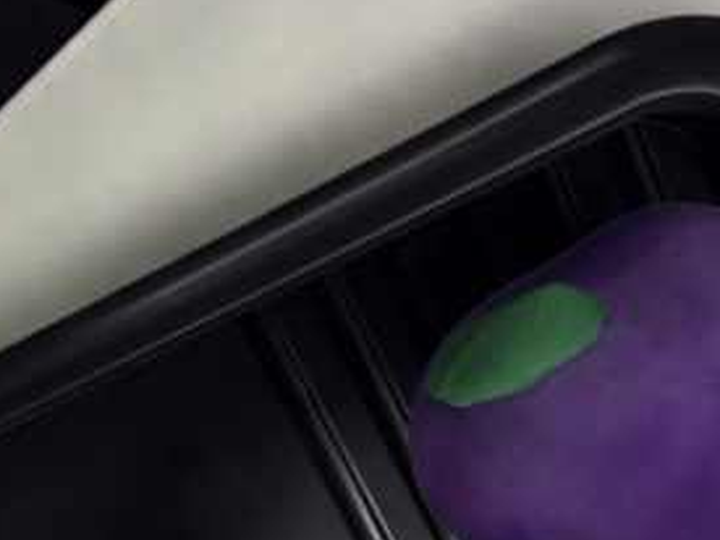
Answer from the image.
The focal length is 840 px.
<question>From this vantage point, how far off is the spot at 250,428? (in inches) Spell it out.</question>
<answer>Eight inches.</answer>
<question>Nearer to camera: the purple eggplant plushie at pixel 713,360, or the spot at 548,56?</question>
<answer>The purple eggplant plushie at pixel 713,360.</answer>
<question>Estimate the camera's range to the spot at 281,58. (in inches) Spell it out.</question>
<answer>Eight inches.</answer>
<question>Guess how far the spot at 244,38 is from the lens. (in inches) Spell it out.</question>
<answer>Eight inches.</answer>
<question>Report the depth value at the spot at 263,234. (in inches) Spell it out.</question>
<answer>Seven inches.</answer>
<question>What's the z-distance of the spot at 257,182 from the camera? (in inches) Spell it out.</question>
<answer>Eight inches.</answer>
<question>Determine the distance from the purple eggplant plushie at pixel 713,360 to the spot at 257,182. (in inches) Spell it out.</question>
<answer>Four inches.</answer>
<question>Looking at this photo, what's the depth of the spot at 619,512? (in inches) Spell it out.</question>
<answer>Six inches.</answer>
